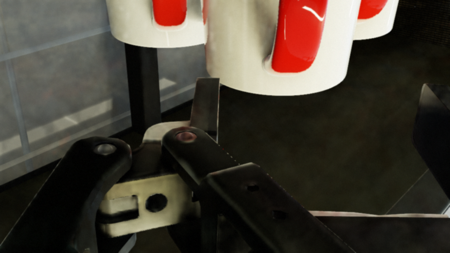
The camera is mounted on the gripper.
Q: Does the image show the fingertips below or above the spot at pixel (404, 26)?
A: below
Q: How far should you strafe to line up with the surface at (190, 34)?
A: left 4.9 cm
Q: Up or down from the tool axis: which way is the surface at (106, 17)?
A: down
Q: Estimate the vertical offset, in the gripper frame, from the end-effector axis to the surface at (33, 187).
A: down 21.0 cm
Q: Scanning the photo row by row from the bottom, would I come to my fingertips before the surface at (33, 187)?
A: no
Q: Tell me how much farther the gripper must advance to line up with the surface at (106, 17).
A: 35.5 cm
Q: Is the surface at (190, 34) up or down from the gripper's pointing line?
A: down
